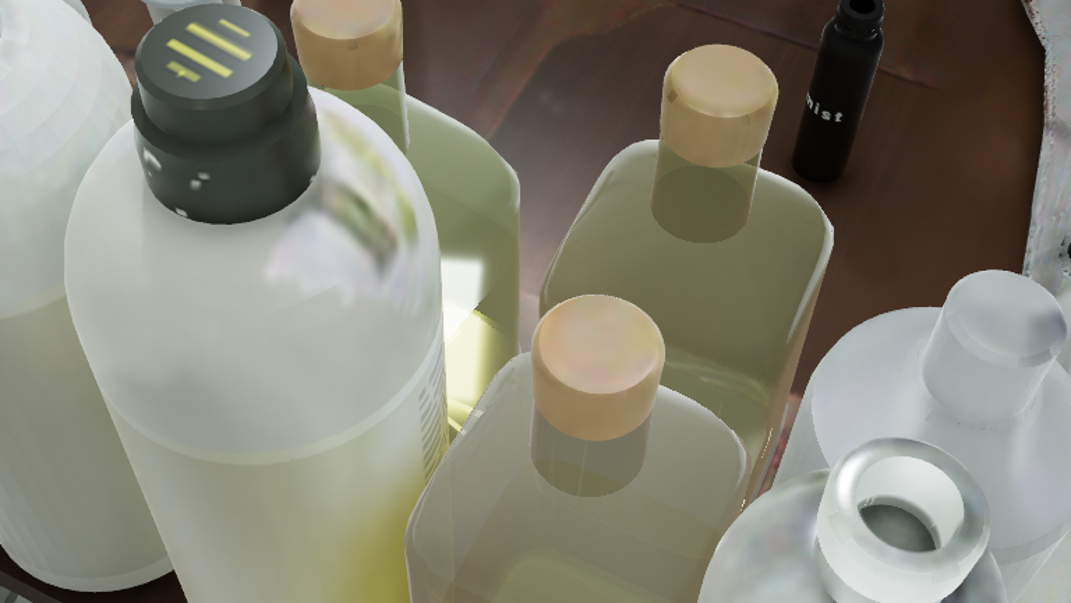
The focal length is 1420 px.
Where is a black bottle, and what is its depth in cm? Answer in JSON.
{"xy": [827, 138], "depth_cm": 56.3}
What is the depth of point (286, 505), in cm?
33.5
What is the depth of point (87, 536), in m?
0.437
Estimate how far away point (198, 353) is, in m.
0.291
